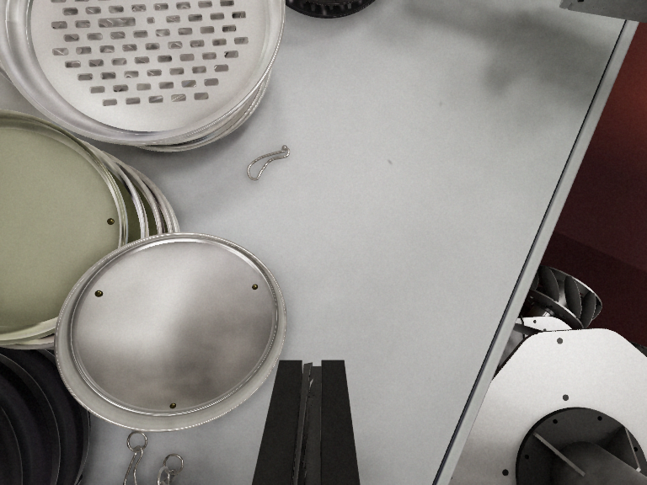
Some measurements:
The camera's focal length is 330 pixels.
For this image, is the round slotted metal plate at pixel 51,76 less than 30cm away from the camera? Yes
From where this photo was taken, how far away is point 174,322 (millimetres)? 235mm
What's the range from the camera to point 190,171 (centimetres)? 27.9cm
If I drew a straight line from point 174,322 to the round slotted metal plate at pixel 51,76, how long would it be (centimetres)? 16.2cm
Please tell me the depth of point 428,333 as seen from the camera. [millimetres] 271mm
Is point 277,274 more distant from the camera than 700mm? No
